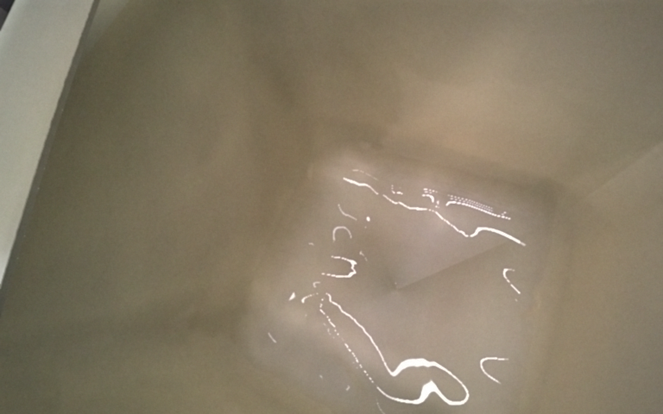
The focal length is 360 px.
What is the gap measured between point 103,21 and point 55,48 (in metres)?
0.024

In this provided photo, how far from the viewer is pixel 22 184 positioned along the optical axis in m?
0.054

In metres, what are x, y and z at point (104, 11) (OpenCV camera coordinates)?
(-0.051, -0.044, 0.082)

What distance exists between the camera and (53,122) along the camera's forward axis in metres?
0.058

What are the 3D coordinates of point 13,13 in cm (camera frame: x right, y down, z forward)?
(-5.9, -3.6, 6.7)

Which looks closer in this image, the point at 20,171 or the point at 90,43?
the point at 20,171

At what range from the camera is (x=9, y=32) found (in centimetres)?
6.5

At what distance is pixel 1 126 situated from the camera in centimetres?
5.7

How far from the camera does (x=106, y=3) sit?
8.2cm

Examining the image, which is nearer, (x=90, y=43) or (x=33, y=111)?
(x=33, y=111)

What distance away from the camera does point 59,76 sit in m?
0.061

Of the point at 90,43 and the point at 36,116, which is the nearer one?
the point at 36,116

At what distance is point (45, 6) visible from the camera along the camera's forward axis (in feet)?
0.222

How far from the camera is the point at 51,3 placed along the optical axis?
0.068 meters

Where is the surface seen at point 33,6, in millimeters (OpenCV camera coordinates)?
(-56, -37, 68)

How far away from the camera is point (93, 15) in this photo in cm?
6.8
